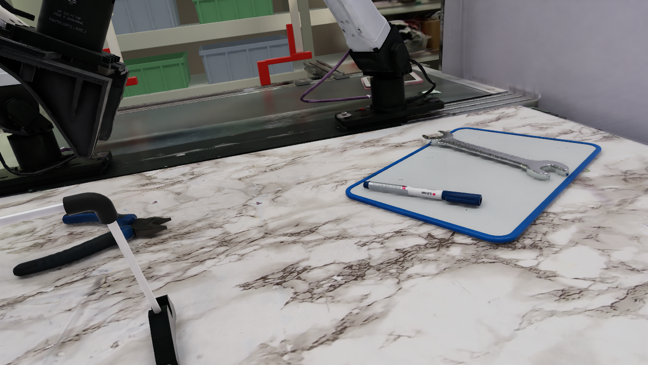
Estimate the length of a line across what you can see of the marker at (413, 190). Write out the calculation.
Real size ≈ 9.8 cm
Edge pixels: (363, 183), (441, 195)
Apparent size = √((441 − 363)² + (195 − 183)²) = 79 px
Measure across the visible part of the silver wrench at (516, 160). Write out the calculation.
Real size ≈ 21.6 cm
Edge pixels: (422, 135), (568, 175)
Apparent size = √((568 − 422)² + (175 − 135)²) = 151 px
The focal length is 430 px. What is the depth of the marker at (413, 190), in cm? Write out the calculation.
Distance from the camera = focal length × real size / apparent size = 430 × 9.8 / 79 = 53.3 cm
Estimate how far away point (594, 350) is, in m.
0.28
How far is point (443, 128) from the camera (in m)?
0.74
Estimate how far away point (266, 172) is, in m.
0.64
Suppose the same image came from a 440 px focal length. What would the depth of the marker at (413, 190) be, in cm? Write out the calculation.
Distance from the camera = focal length × real size / apparent size = 440 × 9.8 / 79 = 54.6 cm
